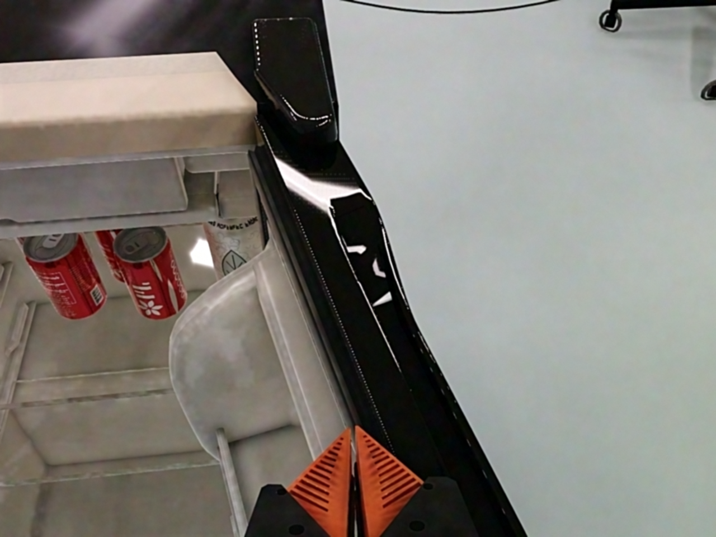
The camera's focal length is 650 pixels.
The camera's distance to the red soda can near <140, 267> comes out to 0.63 metres.
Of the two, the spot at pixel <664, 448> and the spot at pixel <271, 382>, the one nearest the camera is the spot at pixel <271, 382>.
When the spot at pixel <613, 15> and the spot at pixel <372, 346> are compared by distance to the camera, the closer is the spot at pixel <372, 346>.
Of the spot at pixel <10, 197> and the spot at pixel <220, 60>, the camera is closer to the spot at pixel <220, 60>.
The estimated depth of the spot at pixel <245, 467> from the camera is 0.38 metres.
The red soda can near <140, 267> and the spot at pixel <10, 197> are 0.21 metres apart.
